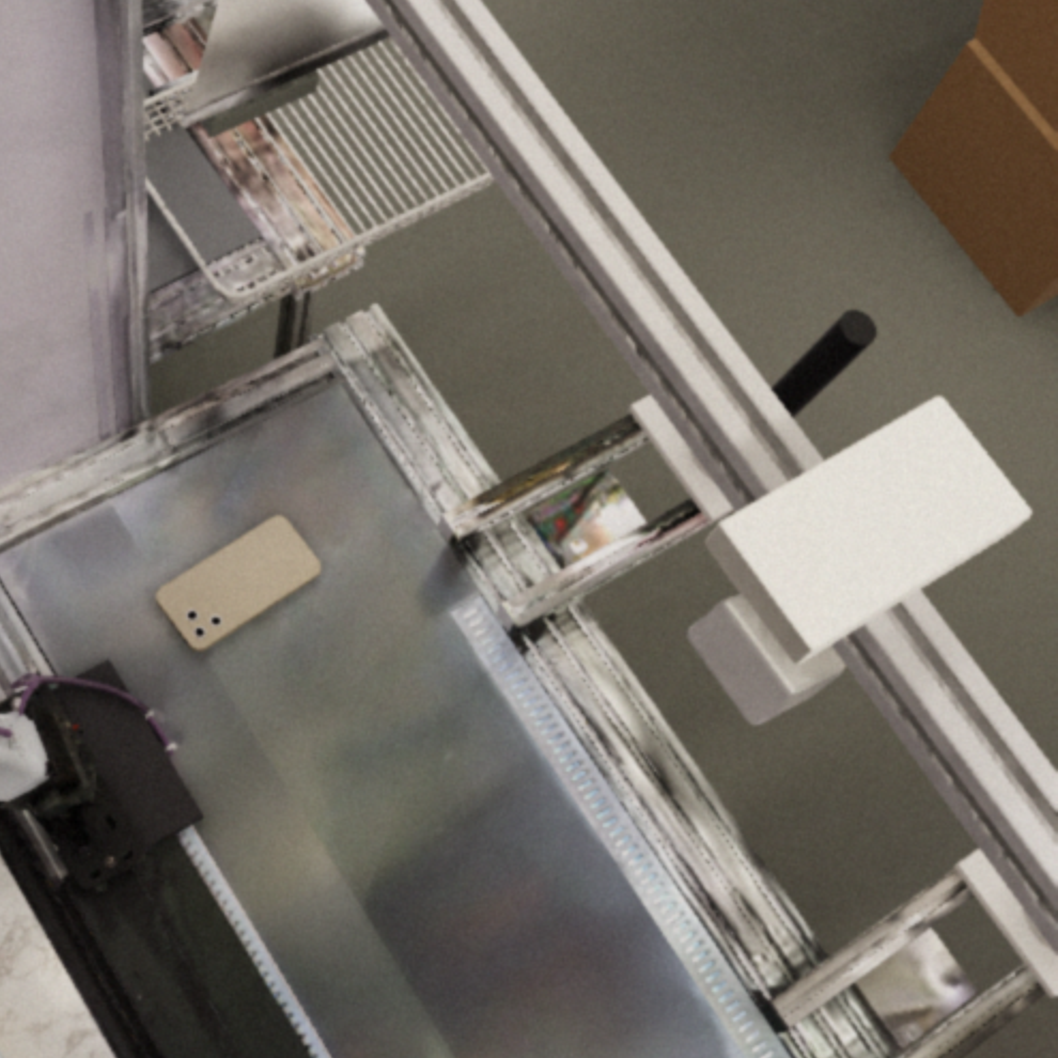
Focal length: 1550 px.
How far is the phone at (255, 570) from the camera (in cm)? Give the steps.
Real size ≈ 16.0 cm
Edge pixels: (173, 625), (303, 540)
Size in the image = √((303 - 173)² + (625 - 540)²) = 155 px
Depth = focal length · real size / size in the image = 1550 · 16.0 / 155 = 160.0 cm
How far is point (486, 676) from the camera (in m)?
1.565
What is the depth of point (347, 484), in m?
1.615
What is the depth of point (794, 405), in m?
1.540
